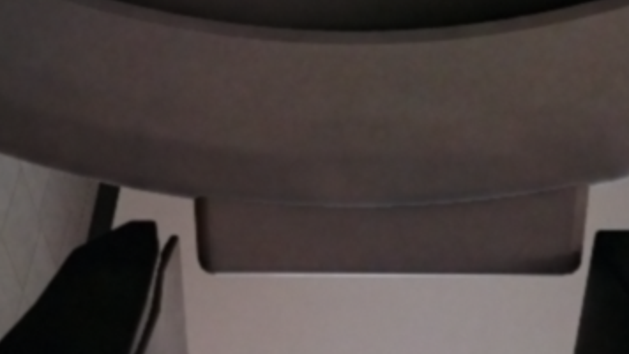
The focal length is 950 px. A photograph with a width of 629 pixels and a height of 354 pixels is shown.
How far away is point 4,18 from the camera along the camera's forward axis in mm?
102

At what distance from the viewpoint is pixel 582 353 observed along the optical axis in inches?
4.66

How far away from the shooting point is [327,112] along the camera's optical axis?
0.341 feet

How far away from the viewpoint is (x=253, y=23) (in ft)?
0.34

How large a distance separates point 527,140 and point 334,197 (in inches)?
0.90

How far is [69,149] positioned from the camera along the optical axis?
0.11m

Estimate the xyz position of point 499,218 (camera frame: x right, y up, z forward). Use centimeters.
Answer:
(2.2, -0.5, 11.2)

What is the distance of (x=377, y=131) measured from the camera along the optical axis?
105 mm

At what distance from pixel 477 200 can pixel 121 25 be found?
4.5 centimetres

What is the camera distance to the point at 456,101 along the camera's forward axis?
10.3cm

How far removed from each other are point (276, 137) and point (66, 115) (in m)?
0.02

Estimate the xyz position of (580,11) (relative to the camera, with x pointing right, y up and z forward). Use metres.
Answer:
(0.028, 0.017, 0.101)

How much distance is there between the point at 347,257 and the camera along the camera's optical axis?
4.51 inches

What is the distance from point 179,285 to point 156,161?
0.02 meters

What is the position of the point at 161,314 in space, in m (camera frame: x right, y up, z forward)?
(-0.016, -0.015, 0.102)

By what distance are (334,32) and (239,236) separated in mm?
28

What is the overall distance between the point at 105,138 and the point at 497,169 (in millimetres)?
45

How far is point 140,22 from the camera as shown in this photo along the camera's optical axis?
102 mm
